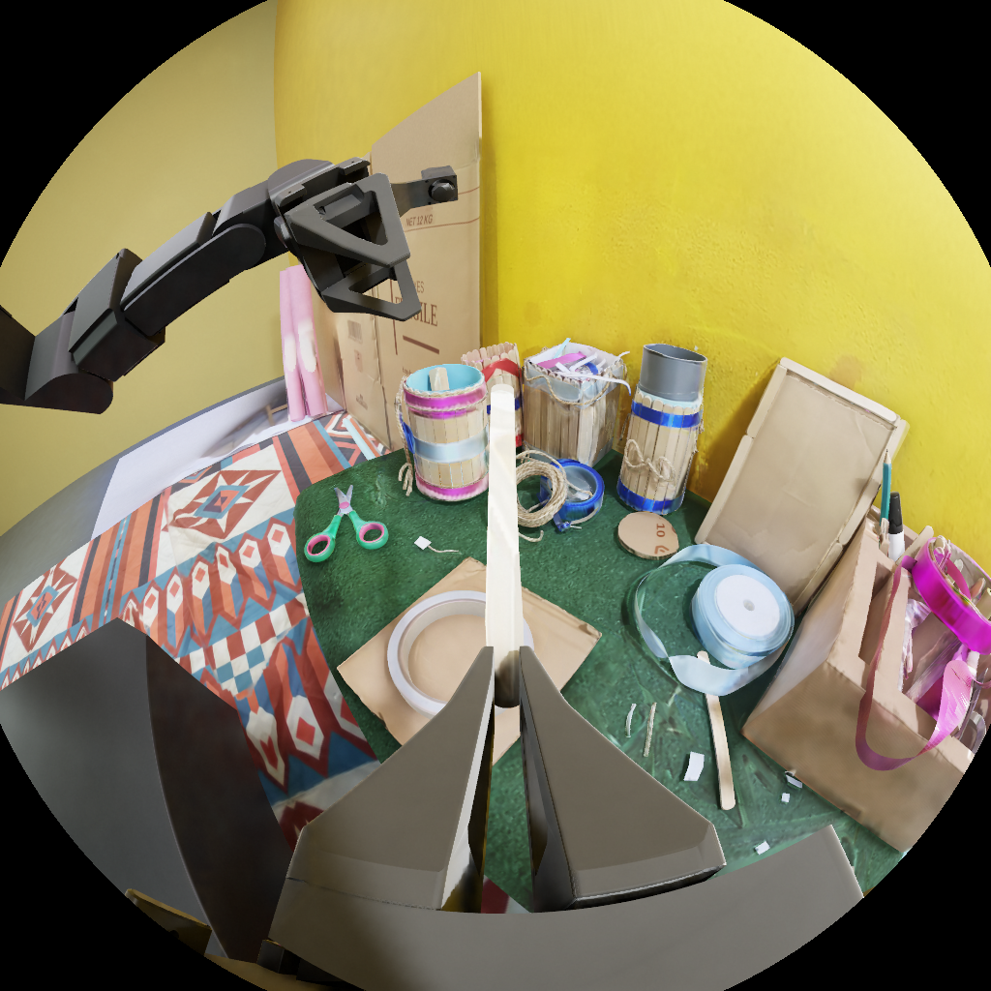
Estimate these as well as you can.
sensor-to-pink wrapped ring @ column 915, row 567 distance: 0.142 m.
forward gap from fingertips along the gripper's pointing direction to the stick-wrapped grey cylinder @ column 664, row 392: 0.231 m.
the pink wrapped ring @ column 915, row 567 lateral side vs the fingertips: Right.
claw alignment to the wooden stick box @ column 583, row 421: Right: 0.079 m; up: 0.023 m.
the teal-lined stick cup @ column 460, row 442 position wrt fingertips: Left: 0.040 m; up: 0.007 m; forward: 0.257 m.
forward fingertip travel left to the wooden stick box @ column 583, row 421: 0.286 m.
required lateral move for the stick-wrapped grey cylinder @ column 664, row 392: Right.
